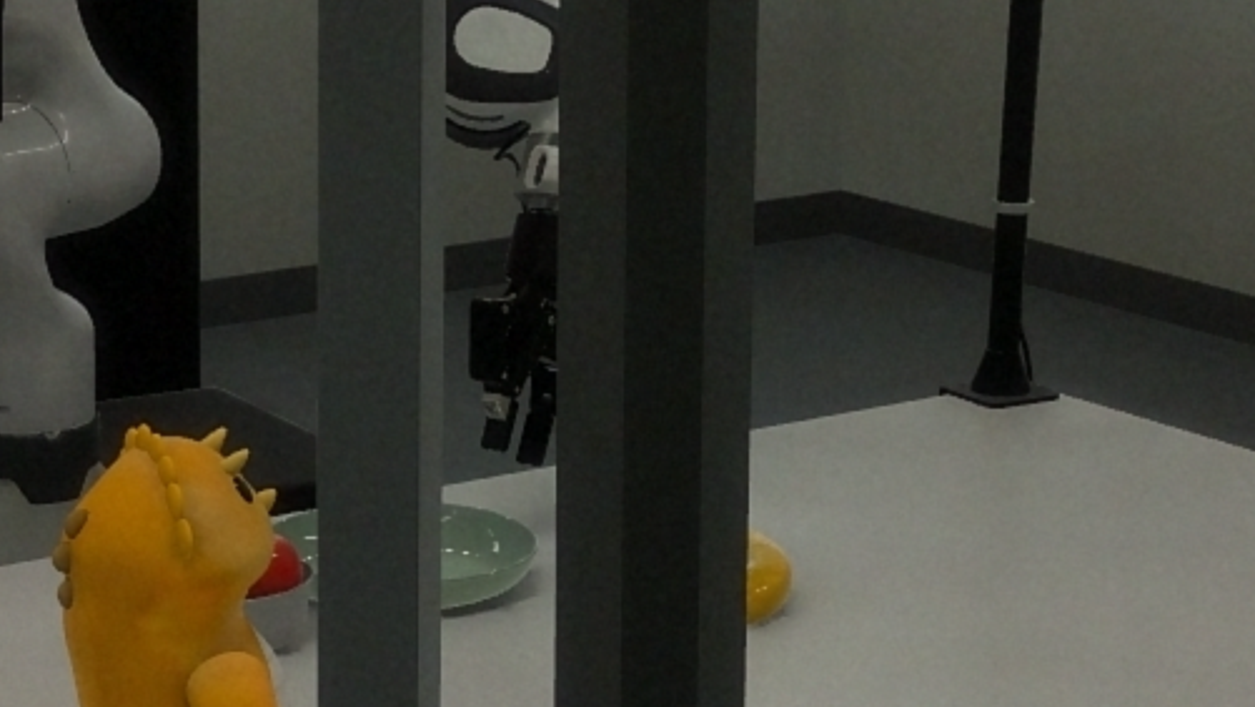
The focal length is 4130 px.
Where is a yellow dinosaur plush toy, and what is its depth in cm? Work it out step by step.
Position in the image: (154, 685)
Edge pixels: (67, 649), (257, 633)
Span in the image = √((257 - 67)² + (649 - 633)²) = 191 px
Actual span ≈ 11.2 cm
Depth = focal length × actual span / span in the image = 4130 × 11.2 / 191 = 242.2 cm
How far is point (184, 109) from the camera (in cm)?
450.1
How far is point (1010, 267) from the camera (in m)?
3.38
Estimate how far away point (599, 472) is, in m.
1.27
